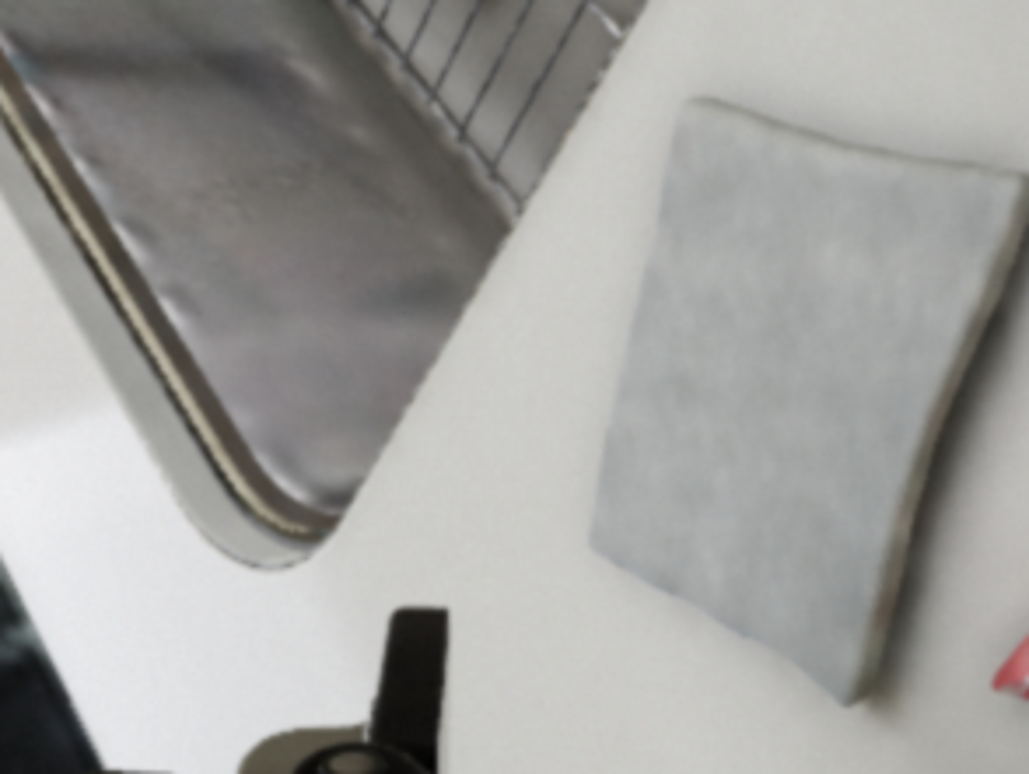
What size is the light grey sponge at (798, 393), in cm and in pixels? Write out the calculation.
Physical span ≈ 9.9 cm
Endpoints: (741, 633), (858, 144)
Span in pixels = √((858 - 741)² + (633 - 144)²) = 503 px
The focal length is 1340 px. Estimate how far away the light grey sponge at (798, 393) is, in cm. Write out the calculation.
Depth = focal length · physical span / span in pixels = 1340 · 9.9 / 503 = 26.4 cm
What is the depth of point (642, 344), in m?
0.29
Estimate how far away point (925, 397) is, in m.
0.23
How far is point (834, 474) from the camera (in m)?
0.25
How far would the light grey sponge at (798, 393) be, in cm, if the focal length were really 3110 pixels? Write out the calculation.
Depth = focal length · physical span / span in pixels = 3110 · 9.9 / 503 = 61.2 cm
